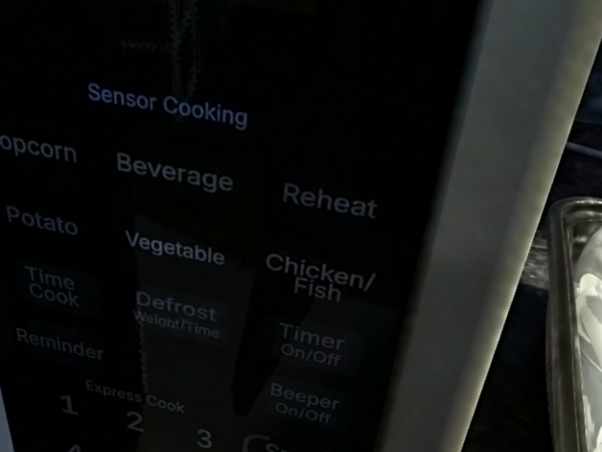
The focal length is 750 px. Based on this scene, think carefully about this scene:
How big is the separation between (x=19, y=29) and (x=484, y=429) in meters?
0.330

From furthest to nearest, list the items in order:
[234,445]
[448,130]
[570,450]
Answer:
[570,450], [234,445], [448,130]

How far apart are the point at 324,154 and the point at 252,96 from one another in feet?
0.046

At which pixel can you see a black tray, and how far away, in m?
[567,430], 0.286 m

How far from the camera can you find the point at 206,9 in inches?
4.15

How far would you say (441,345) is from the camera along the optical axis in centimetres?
12.8

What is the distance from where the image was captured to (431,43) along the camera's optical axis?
0.335ft

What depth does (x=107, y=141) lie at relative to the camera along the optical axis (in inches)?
4.78

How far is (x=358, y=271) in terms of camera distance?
12.6 cm

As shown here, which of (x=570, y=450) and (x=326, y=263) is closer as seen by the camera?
(x=326, y=263)

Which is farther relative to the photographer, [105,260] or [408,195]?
[105,260]

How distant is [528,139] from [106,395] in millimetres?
102

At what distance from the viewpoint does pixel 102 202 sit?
0.129 meters

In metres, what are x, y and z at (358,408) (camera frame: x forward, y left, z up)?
(0.144, -0.011, -0.035)

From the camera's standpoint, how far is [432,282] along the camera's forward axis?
121mm

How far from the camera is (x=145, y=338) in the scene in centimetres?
14.6

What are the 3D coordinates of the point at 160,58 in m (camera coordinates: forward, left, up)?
(0.111, 0.021, 0.025)

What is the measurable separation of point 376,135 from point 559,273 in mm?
277
